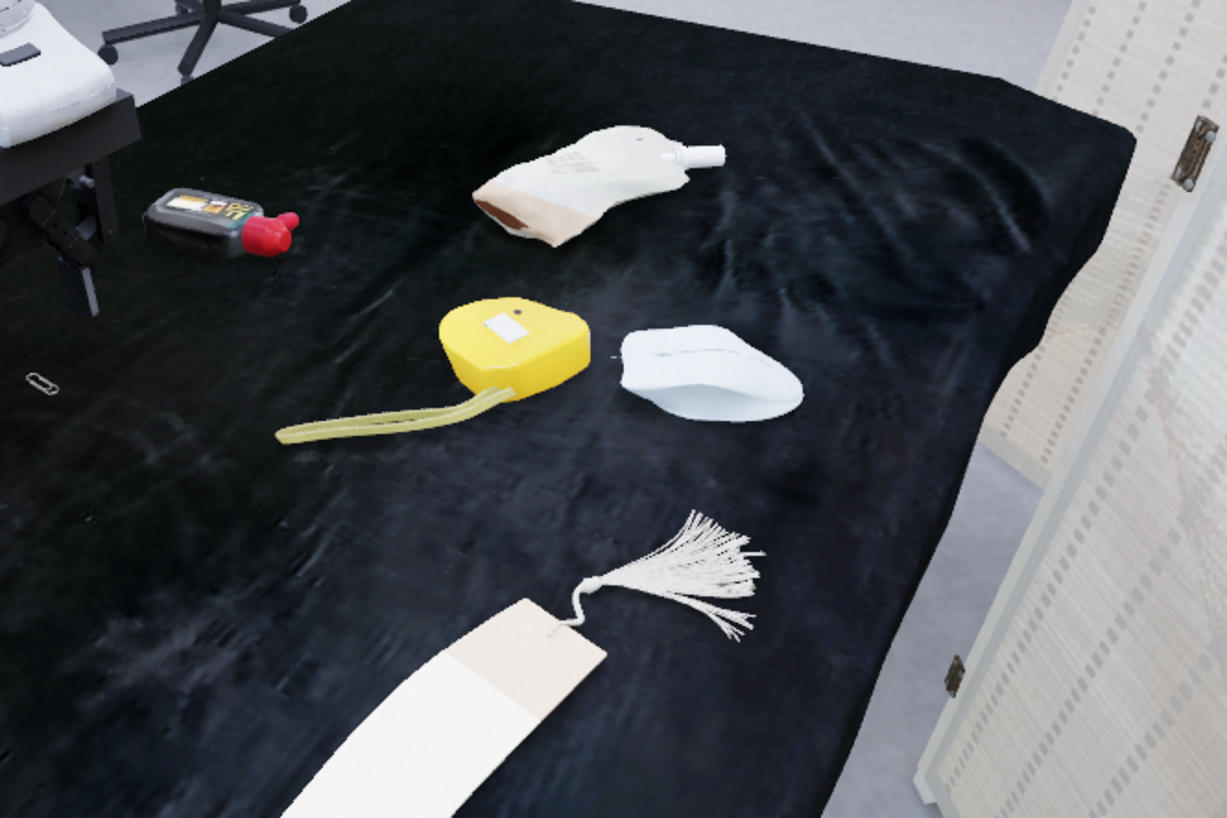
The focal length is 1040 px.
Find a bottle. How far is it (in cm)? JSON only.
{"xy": [198, 226], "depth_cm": 74.3}
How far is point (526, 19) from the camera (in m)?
1.159
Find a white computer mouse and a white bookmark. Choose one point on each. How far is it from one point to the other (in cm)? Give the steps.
White computer mouse: at (652, 364), depth ≈ 61.5 cm
White bookmark: at (393, 759), depth ≈ 43.4 cm
Gap across the image ≈ 20.6 cm
Depth gap = 61.5 - 43.4 = 18.1 cm
Straight-line distance = √(gap across the image² + depth gap²) = √(20.6² + 18.1²) = 27.4 cm
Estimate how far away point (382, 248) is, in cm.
77.0
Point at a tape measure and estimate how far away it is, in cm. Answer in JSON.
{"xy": [495, 364], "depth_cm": 60.5}
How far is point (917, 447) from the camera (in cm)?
59.2
